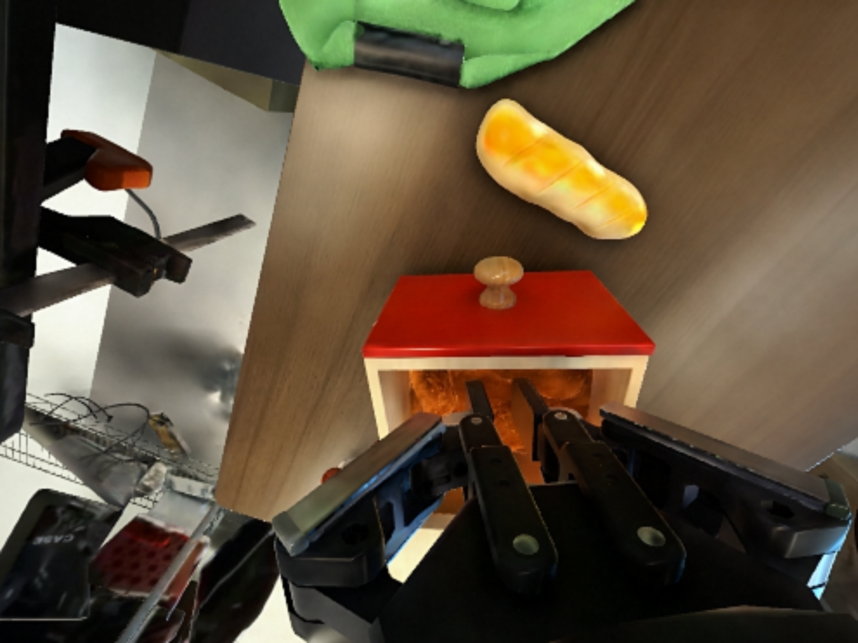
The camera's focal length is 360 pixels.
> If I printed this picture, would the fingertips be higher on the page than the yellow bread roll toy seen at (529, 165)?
No.
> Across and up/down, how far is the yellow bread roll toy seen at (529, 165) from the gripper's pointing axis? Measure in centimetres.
It's 1.8 centimetres right and 10.6 centimetres up in the gripper's frame.
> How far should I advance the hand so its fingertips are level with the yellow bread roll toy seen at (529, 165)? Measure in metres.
0.035 metres forward.
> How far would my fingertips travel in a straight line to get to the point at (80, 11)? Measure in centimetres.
33.1 centimetres in a straight line.
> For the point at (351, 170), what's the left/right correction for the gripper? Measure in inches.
Approximately 2.9 inches left.
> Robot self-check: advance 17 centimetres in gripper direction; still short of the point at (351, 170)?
No
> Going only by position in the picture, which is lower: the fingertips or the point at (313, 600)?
In the picture, the point at (313, 600) appears lower than the fingertips.
